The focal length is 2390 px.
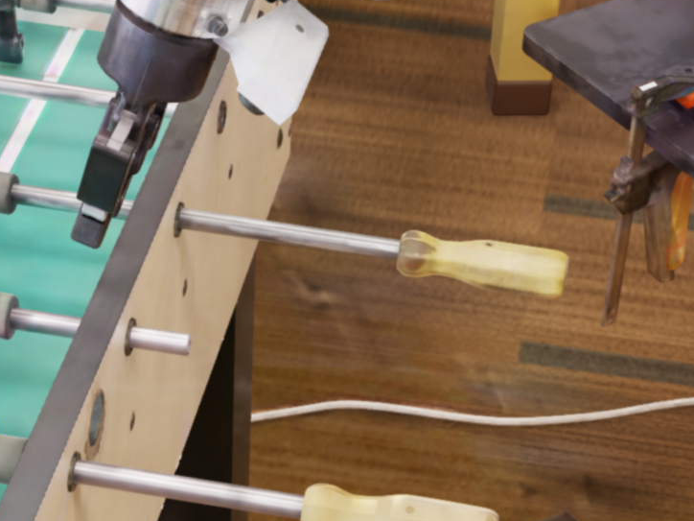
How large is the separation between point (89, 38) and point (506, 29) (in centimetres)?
132.8

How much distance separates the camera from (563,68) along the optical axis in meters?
2.20

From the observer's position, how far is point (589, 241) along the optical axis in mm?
3255

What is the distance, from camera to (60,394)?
1590 millimetres

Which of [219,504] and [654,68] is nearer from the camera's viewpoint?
[219,504]

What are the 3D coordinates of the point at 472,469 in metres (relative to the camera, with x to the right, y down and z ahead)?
(0.149, 0.250, 2.859)

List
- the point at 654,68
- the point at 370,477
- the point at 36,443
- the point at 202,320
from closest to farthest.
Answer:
the point at 36,443
the point at 202,320
the point at 654,68
the point at 370,477

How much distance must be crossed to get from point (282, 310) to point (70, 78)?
1016 millimetres

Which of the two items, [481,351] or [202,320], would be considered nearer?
[202,320]

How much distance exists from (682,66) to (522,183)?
1.18m

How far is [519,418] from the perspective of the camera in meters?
2.92

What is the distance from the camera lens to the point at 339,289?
313.7 cm

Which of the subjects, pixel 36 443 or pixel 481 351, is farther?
pixel 481 351

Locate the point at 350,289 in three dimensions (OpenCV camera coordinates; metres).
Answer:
(0.004, 0.038, 3.138)

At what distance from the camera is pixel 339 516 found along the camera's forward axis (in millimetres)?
1546

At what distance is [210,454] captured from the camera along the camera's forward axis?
2.45 meters

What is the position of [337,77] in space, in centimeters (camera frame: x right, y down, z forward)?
(-1.4, -27.3, 356.4)

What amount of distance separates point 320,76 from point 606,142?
44.0 centimetres

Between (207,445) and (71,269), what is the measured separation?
0.59 meters

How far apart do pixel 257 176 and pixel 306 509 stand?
67.9 cm

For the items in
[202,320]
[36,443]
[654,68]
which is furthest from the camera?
[654,68]

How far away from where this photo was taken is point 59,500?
5.099 ft

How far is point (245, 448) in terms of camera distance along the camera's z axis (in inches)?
99.79
